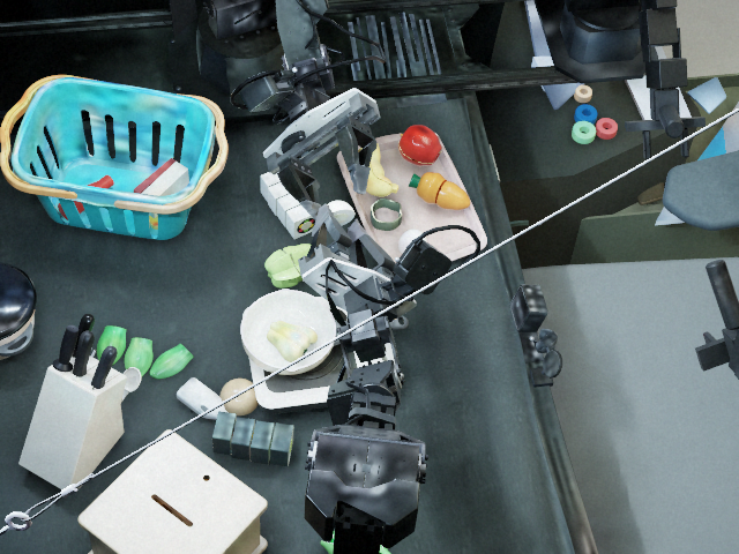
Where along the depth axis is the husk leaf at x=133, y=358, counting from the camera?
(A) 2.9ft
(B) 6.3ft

(B) 6.3ft

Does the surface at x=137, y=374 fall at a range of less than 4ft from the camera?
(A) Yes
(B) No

(B) No

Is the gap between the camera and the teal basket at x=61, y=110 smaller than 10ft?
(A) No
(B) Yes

(B) Yes

